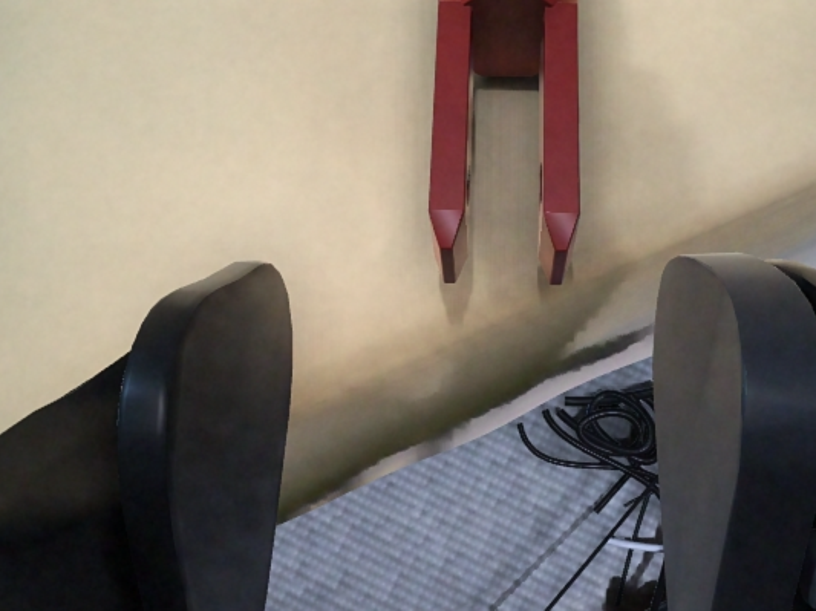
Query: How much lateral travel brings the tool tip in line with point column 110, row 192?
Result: Left 59 mm
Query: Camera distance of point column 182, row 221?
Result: 158 mm
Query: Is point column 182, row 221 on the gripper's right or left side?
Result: Left
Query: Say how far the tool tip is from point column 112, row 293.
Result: 69 mm
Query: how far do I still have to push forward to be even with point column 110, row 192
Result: 43 mm
